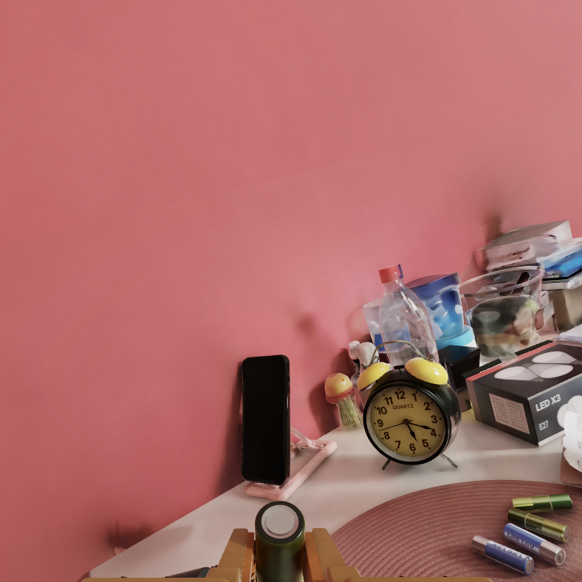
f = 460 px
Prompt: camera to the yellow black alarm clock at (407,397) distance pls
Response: 54.4 centimeters

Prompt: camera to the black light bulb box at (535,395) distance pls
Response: 53.8 centimeters

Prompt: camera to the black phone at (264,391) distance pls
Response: 64.6 centimeters

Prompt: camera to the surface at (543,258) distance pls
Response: 87.6 centimeters

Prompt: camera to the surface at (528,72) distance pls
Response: 109.6 centimeters

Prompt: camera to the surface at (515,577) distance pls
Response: 36.8 centimeters

